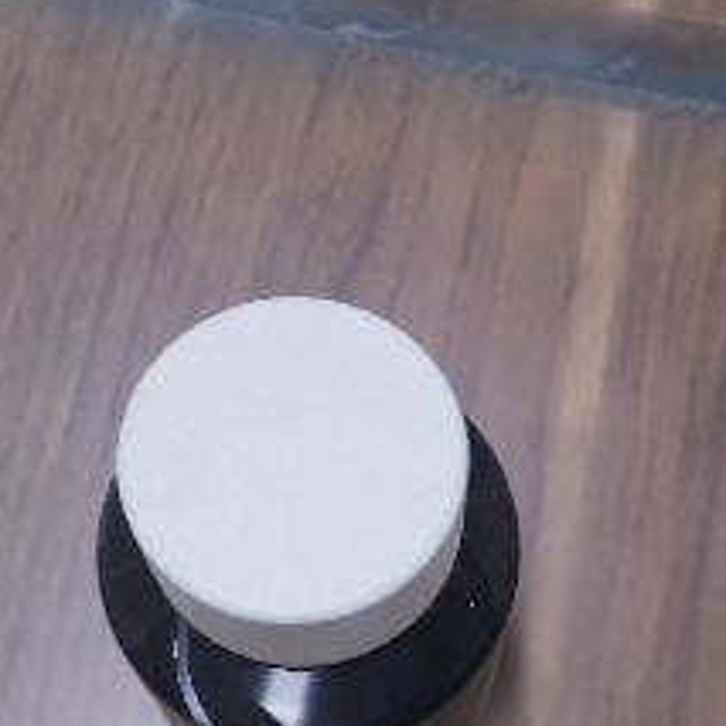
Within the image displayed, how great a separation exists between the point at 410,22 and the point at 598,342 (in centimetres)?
6.8

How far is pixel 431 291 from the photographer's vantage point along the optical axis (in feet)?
0.864

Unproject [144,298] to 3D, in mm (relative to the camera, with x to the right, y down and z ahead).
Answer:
(-35, -10, 264)

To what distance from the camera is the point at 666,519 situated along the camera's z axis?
0.246 m

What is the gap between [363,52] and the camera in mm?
282

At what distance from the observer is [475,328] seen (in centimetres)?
26.0

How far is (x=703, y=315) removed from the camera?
0.261 metres

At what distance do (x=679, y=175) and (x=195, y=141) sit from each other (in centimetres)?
8.2

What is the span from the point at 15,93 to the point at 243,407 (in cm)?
13.0

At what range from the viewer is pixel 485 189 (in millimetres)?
271

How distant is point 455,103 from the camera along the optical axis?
0.912 feet

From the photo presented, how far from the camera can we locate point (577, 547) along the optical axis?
0.244 meters

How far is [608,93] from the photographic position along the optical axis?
0.914 ft

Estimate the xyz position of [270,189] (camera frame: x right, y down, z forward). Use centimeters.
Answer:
(-1.5, -2.9, 27.2)

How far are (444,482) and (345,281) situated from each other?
10.4 cm

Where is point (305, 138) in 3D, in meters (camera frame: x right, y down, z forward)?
(-0.009, -0.038, 0.276)
